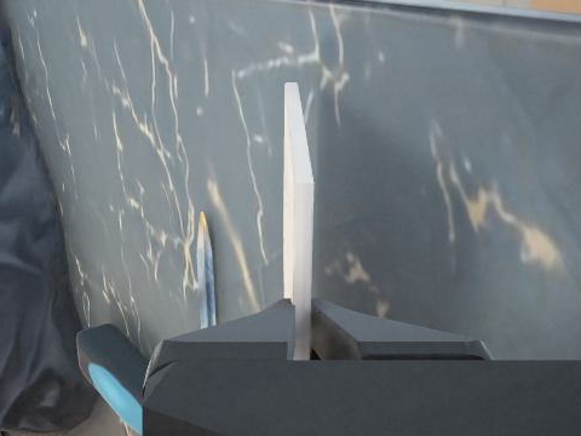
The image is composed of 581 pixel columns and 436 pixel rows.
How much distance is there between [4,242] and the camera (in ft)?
1.63

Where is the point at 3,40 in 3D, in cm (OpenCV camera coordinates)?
(-18.7, -11.6, 51.1)

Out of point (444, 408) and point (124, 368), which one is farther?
point (124, 368)

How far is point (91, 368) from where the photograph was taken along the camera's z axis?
0.43m

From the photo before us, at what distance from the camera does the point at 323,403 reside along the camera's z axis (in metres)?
0.10

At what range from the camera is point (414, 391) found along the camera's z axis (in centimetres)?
10.5

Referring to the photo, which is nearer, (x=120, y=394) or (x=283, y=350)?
(x=283, y=350)

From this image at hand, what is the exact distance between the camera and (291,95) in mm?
227

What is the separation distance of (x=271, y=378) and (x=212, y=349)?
0.01 meters

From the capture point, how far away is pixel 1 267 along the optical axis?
0.50 m

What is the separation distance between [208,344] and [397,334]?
0.096ft

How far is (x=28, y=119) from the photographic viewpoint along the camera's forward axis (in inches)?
20.26

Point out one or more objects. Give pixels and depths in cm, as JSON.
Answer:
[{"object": "thin rectangular panel", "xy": [303, 250], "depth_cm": 16.5}, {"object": "grey pen", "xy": [202, 274], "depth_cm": 33.7}]

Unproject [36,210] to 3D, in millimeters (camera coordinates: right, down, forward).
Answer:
(-163, -5, 503)

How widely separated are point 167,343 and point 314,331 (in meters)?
0.06

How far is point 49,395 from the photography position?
1.703 ft
